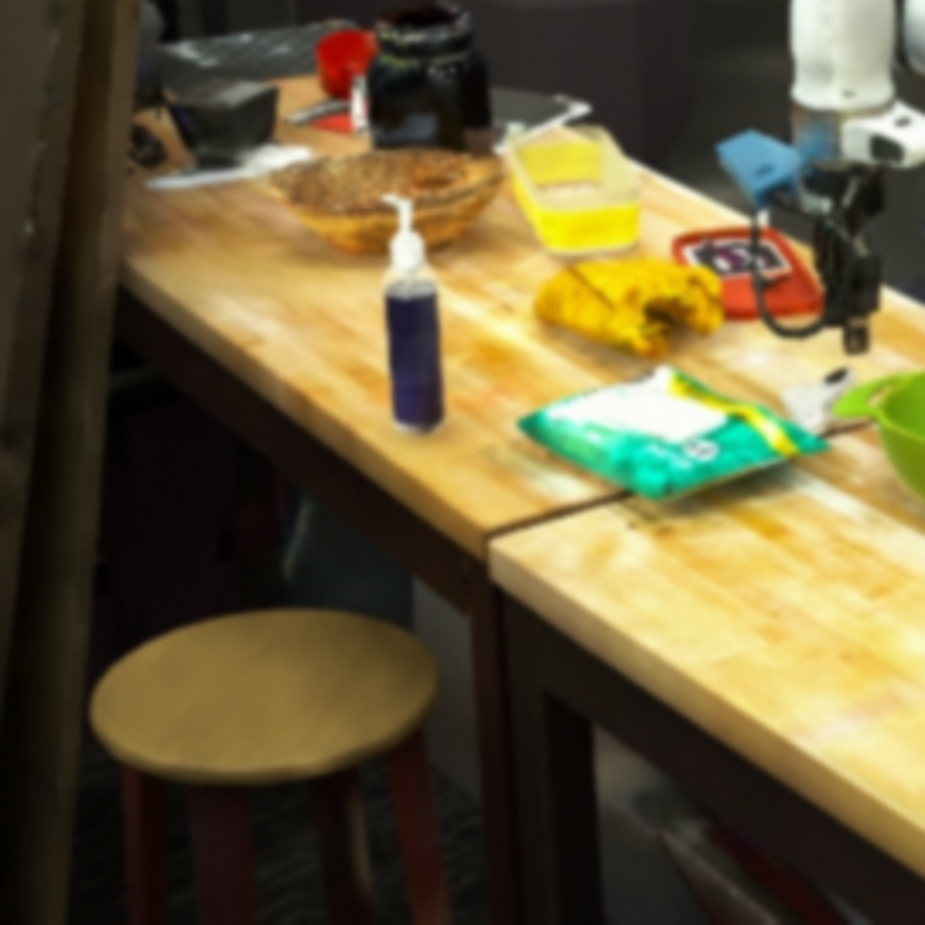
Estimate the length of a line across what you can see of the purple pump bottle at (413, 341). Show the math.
Actual size ≈ 21.3 cm
Edges: (403, 198), (421, 433)
Size in the image = √((421 - 403)² + (433 - 198)²) = 236 px
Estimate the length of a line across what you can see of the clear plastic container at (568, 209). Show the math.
Actual size ≈ 14.1 cm
Edges: (515, 198), (641, 184)
Size in the image = √((641 - 515)² + (198 - 184)²) = 127 px
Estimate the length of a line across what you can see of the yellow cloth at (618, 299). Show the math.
Actual size ≈ 17.8 cm
Edges: (542, 283), (723, 323)
Size in the image = √((723 - 542)² + (323 - 283)²) = 185 px
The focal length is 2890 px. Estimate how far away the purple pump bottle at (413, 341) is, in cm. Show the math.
Distance = focal length · actual size / size in the image = 2890 · 21.3 / 236 = 260.8 cm
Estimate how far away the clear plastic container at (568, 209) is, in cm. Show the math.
Distance = focal length · actual size / size in the image = 2890 · 14.1 / 127 = 320.9 cm
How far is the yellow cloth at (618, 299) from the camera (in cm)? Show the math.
Distance = focal length · actual size / size in the image = 2890 · 17.8 / 185 = 278.1 cm
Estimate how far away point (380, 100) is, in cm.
318.3
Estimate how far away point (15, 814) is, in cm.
327.1
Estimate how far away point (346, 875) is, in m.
3.059
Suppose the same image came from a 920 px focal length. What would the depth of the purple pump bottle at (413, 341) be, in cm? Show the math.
Distance = focal length · actual size / size in the image = 920 · 21.3 / 236 = 83.0 cm
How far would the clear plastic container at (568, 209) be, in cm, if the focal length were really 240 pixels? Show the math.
Distance = focal length · actual size / size in the image = 240 · 14.1 / 127 = 26.6 cm
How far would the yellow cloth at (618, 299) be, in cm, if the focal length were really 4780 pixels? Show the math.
Distance = focal length · actual size / size in the image = 4780 · 17.8 / 185 = 459.9 cm
